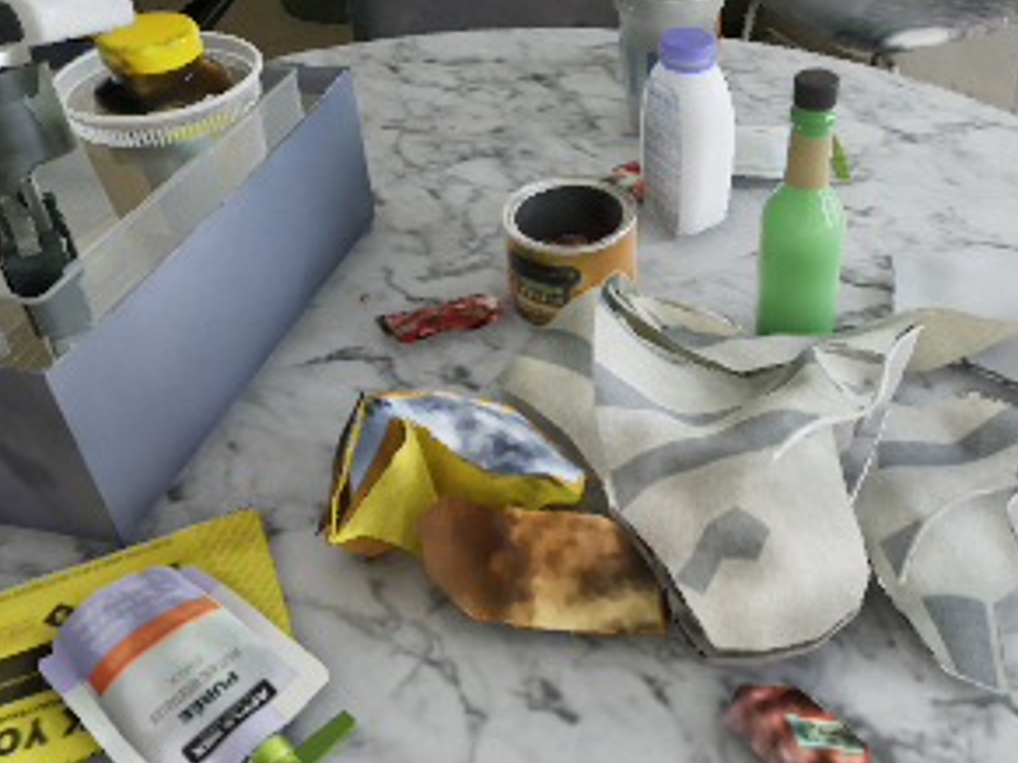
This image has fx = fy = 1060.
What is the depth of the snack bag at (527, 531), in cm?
48.0
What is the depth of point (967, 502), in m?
0.51
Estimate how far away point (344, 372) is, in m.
0.63
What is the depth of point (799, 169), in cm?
57.1
